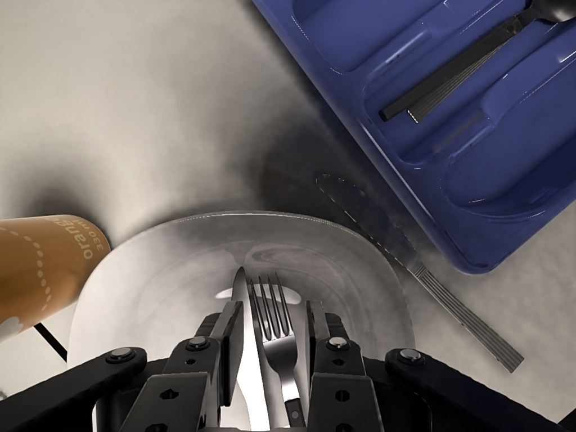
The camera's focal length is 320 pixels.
[INFO] forward reach from the jaw tips to the spoon at column 562, row 12: 10.9 centimetres
[INFO] lateral correction for the ribbed knife at column 406, row 256: right
[INFO] wrist image vertical delta from the tool axis to the spoon at column 562, row 12: up 18.2 centimetres
[INFO] Image up/down needed from the tool axis for the fork at column 287, row 351: down
[INFO] TCP to the fork at column 287, row 351 along tool axis: 8.7 centimetres
[INFO] the spoon at column 562, row 12 side-to-side offset from the gripper axis: right 20.1 centimetres
